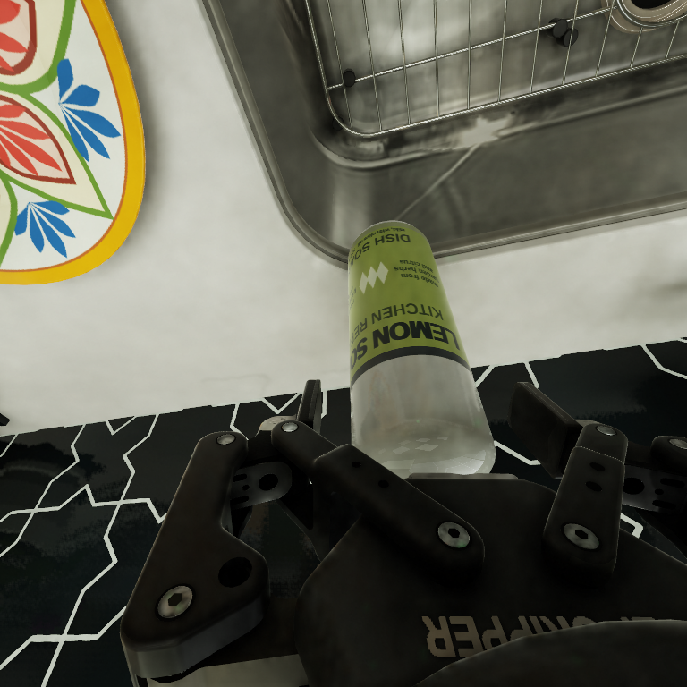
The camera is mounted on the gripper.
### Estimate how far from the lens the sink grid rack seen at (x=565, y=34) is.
34.9 centimeters

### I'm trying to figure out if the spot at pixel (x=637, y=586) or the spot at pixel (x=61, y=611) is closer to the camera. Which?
the spot at pixel (x=637, y=586)

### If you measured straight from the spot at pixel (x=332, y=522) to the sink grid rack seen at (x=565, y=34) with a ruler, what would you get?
49.4 centimeters

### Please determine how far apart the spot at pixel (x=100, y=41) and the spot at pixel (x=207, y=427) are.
33.4 centimeters

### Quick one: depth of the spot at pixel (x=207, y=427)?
39.6 centimeters

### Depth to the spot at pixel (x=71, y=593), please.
30.6 centimeters

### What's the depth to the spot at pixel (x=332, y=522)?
9.1 centimeters

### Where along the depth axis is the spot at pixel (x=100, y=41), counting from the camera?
16.1 centimeters

